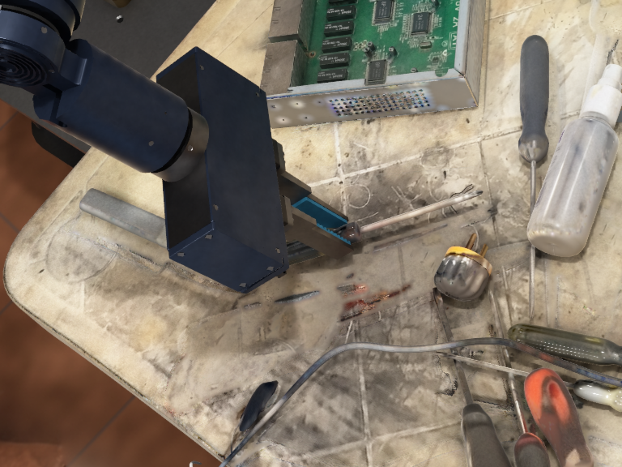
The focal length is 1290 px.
- What's the spatial distance between the dark grey handled screwdriver at 478,422 and the dark grey cord at 262,388?
- ~17.1 cm
- How far from the camera would you say the dark grey cord at 262,388 is?
- ~95.5 cm
- What's the range from the camera to the dark grey handled screwdriver at 478,422?
- ~87.2 cm
- From the camera, how far is the clear spray bottle at 586,178?
- ~92.2 cm
- closest to cam between pixel 431,212 and pixel 260,261?
- pixel 260,261
